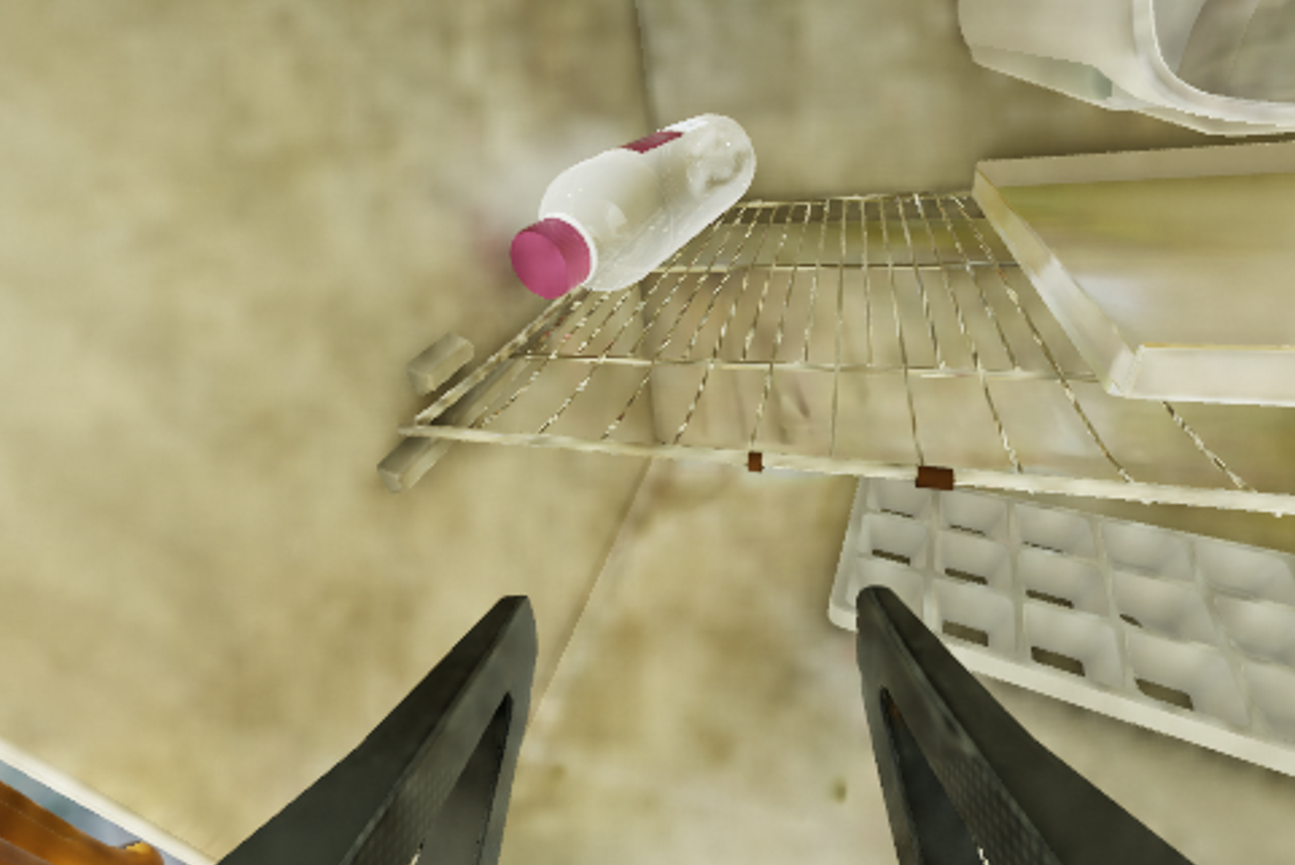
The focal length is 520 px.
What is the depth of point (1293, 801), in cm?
20.0
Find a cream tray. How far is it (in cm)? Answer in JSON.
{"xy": [1282, 273], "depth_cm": 18.4}
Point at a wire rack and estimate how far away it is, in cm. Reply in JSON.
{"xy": [1274, 502], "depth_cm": 10.6}
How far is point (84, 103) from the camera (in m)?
0.099
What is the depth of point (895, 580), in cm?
28.3
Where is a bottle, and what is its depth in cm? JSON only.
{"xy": [615, 189], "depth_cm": 22.1}
